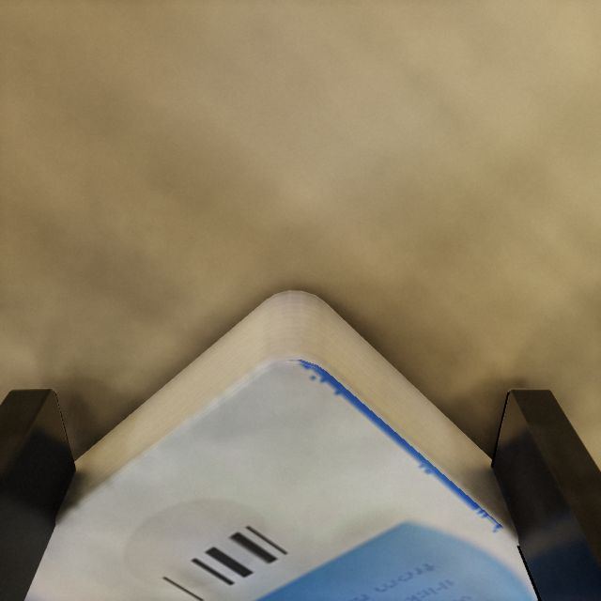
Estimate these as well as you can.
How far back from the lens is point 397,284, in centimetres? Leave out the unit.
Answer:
9.3
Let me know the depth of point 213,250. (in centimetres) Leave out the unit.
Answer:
9.0
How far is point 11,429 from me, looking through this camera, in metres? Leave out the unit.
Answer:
0.087
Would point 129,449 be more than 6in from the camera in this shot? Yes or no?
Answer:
no
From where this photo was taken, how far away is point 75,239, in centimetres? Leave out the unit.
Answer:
8.9
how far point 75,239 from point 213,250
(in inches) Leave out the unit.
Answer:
0.9
